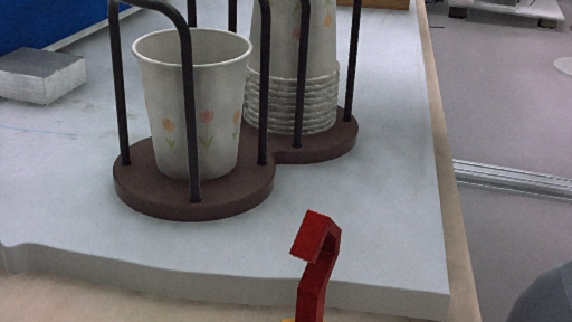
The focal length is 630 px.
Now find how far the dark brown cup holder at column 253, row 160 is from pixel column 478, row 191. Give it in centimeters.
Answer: 139.5 cm
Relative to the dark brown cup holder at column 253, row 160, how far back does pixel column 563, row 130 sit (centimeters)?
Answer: 167.5 cm
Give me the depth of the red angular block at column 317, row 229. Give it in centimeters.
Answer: 24.8 cm
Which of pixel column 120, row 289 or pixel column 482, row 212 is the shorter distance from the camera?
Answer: pixel column 120, row 289
